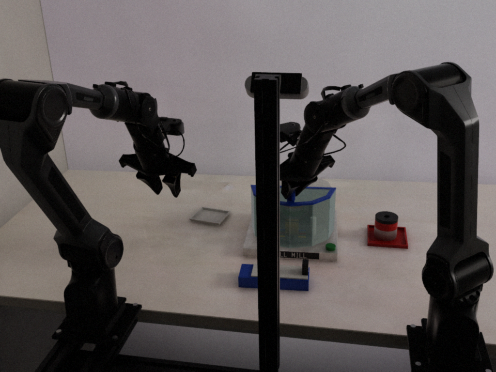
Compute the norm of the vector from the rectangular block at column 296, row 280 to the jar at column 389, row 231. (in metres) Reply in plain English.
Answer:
Somewhere around 0.29m.
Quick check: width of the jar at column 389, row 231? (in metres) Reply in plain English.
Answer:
About 0.05m, judging by the image.
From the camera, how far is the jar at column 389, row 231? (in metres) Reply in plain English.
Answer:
Depth: 1.27m.
